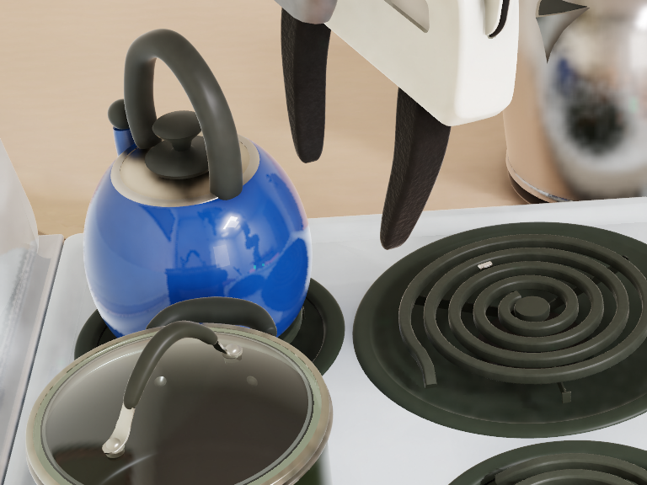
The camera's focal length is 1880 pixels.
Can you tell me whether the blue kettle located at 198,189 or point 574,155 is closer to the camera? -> The blue kettle located at 198,189
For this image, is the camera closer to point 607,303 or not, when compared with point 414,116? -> No
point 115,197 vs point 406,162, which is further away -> Point 115,197
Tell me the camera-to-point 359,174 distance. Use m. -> About 1.55 m
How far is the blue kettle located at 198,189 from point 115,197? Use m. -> About 0.06 m
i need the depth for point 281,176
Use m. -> About 1.27 m
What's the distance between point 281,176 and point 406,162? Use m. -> About 0.35 m
